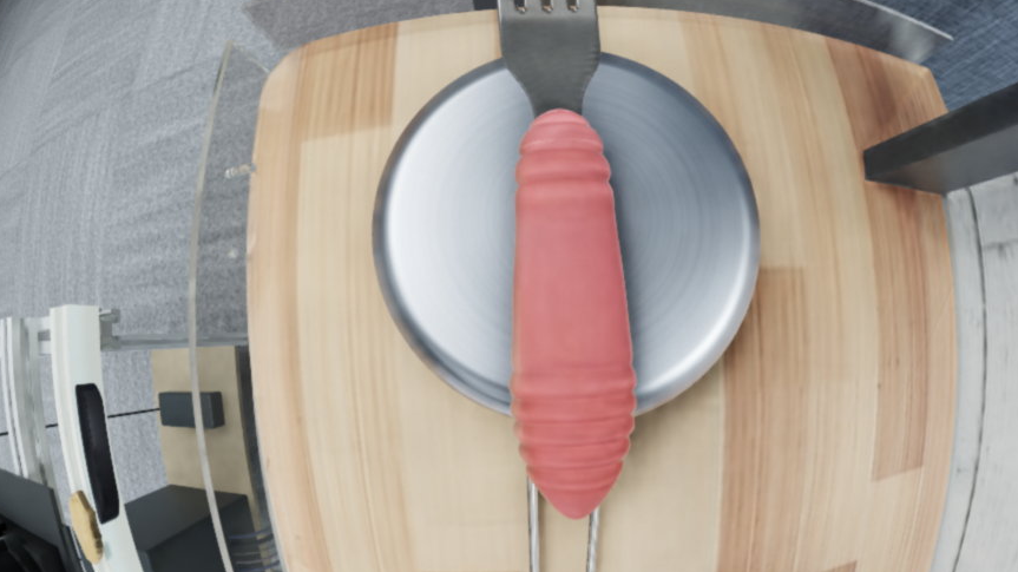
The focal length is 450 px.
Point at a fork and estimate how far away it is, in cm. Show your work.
Position in the image: (560, 164)
Edges: (515, 235), (616, 231)
Size in the image = sqrt((616 - 515)**2 + (235 - 231)**2) = 101 px
Physical size ~ 1.8 cm
Depth = focal length * physical size / size in the image = 450 * 1.8 / 101 = 8.0 cm
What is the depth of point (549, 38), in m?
0.09
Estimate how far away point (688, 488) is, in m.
0.12
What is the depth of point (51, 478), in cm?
13.5
